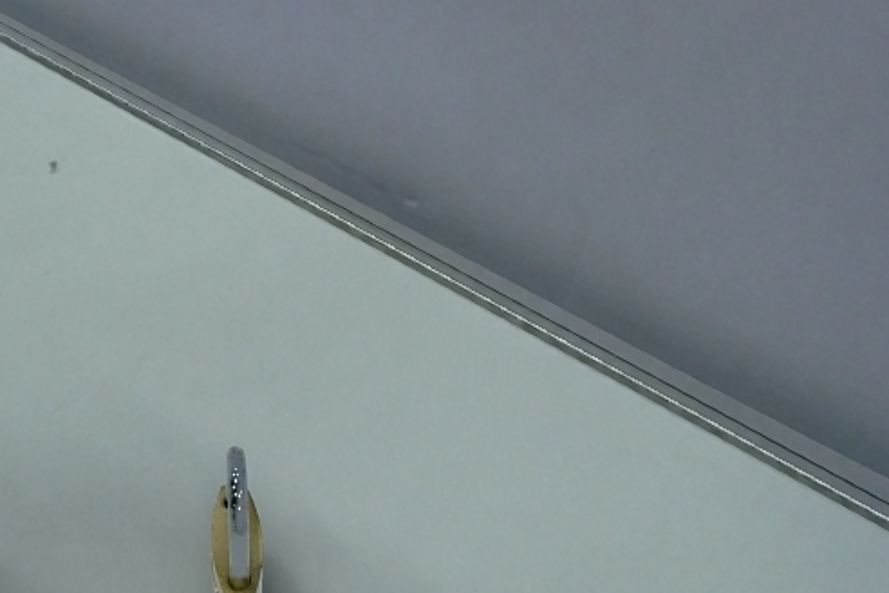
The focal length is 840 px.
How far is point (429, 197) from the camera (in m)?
0.509
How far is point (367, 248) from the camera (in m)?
0.485
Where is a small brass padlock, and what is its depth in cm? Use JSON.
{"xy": [237, 548], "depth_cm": 27.0}
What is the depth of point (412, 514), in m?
0.367
